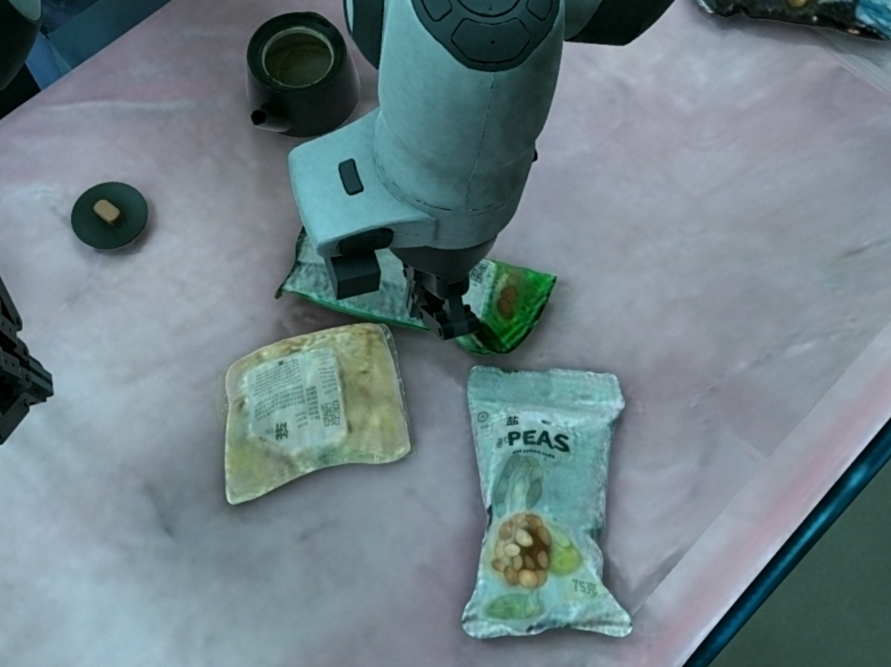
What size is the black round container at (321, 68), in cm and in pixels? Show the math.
True size: about 10.3 cm
Edge pixels: (302, 12), (302, 137)
Size in pixels = 137 - 12 = 125 px
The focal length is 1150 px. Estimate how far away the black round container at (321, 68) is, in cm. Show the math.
Depth = focal length * true size / size in pixels = 1150 * 10.3 / 125 = 94.8 cm
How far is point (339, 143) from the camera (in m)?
0.637
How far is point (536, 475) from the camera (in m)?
0.843
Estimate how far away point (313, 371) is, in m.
0.861
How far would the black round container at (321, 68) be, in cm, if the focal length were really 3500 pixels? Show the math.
Depth = focal length * true size / size in pixels = 3500 * 10.3 / 125 = 288.4 cm
